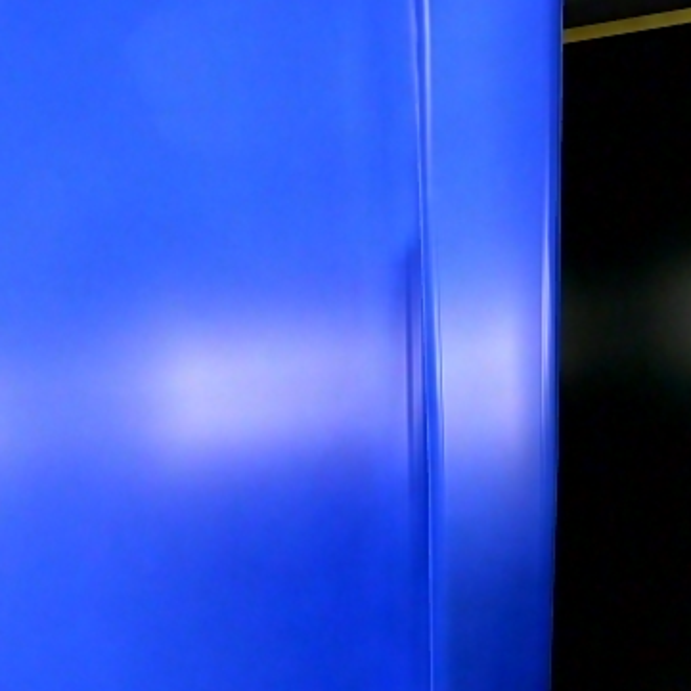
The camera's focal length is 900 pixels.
[request] Say the depth of the spot at pixel (x=529, y=67). Use cm. No need to be exact. Tell me briefly.
[reply] The spot at pixel (x=529, y=67) sits 10 cm from the camera.
[request] Tell me: the spot at pixel (x=452, y=661) or the spot at pixel (x=18, y=485), which is nearer the camera? Use a full sentence.
[reply] Between the spot at pixel (x=18, y=485) and the spot at pixel (x=452, y=661), the nearer to the camera turns out to be the spot at pixel (x=452, y=661).
[request] What distance separates the spot at pixel (x=326, y=374) from the camera? Use cm. No need to be exact. Tell me briefly.
[reply] The spot at pixel (x=326, y=374) sits 15 cm from the camera.
[request] How far off is the spot at pixel (x=215, y=362) from whoever took this picture? Use cm. No need to be exact. Tell me briefly.
[reply] The spot at pixel (x=215, y=362) sits 16 cm from the camera.
[request] Which is farther from the spot the photo was taken from, the spot at pixel (x=684, y=598) or the spot at pixel (x=481, y=657)? Use a full sentence.
[reply] Of the two, the spot at pixel (x=684, y=598) and the spot at pixel (x=481, y=657), the farther is the spot at pixel (x=684, y=598).
[request] How far are the spot at pixel (x=529, y=67) and the spot at pixel (x=18, y=485) from each other? Use cm. No need to be exact. Reply in plain English.
[reply] Straight-line distance, the spot at pixel (x=529, y=67) to the spot at pixel (x=18, y=485): 12 cm.
[request] Measure the spot at pixel (x=684, y=598) to the spot at pixel (x=452, y=661), straight line. Use cm. No need to be exact. Use a full sentence.
[reply] The direct distance between the spot at pixel (x=684, y=598) and the spot at pixel (x=452, y=661) works out to 19 cm.
